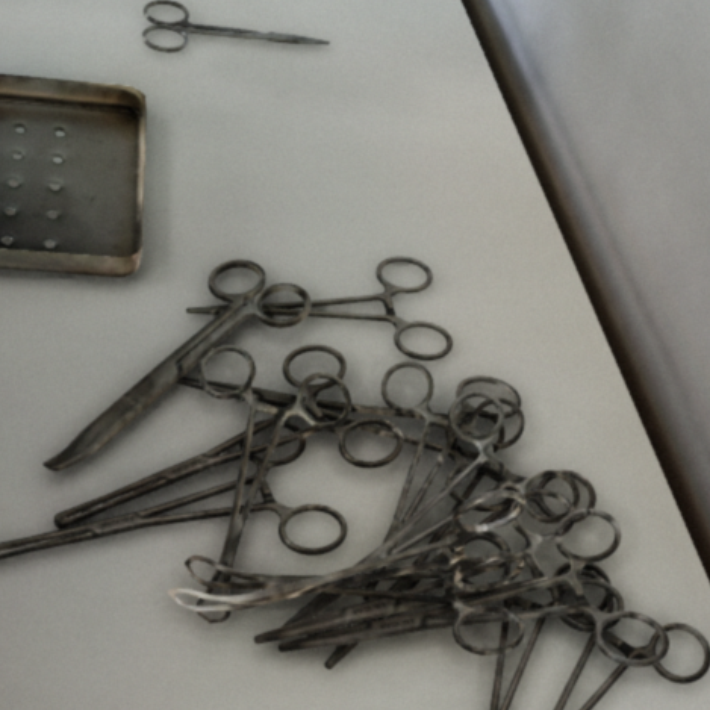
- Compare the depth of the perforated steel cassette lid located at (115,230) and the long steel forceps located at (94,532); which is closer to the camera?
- the long steel forceps
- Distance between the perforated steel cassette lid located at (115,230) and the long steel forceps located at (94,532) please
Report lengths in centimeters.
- 17.8cm
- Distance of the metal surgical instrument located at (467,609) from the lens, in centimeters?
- 62.7cm
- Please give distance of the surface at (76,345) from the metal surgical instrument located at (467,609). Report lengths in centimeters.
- 21.3cm
